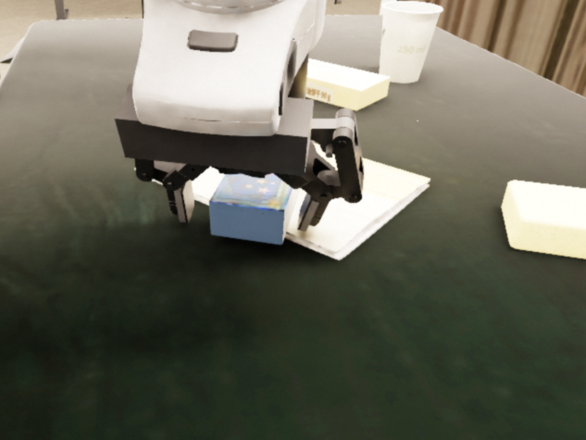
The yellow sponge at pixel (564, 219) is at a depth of 16 inches.
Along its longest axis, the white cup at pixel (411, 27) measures 4 inches.
